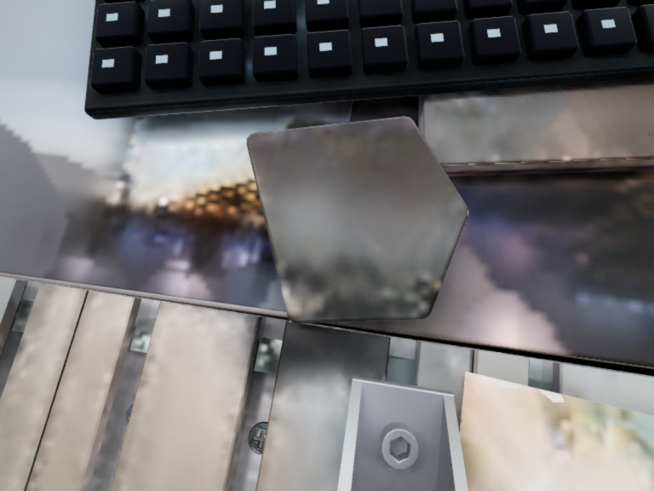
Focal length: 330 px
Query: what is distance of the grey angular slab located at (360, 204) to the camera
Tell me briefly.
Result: 99 mm.
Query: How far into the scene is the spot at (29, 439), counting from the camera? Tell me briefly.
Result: Its depth is about 101 mm.
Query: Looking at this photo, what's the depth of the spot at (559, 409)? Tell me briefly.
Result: Somewhere near 84 mm.
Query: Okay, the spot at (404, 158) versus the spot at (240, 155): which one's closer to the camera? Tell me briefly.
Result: The spot at (404, 158) is nearer.
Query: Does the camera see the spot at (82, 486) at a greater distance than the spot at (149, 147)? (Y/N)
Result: N
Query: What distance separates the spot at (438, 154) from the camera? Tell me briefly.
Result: 111 mm.
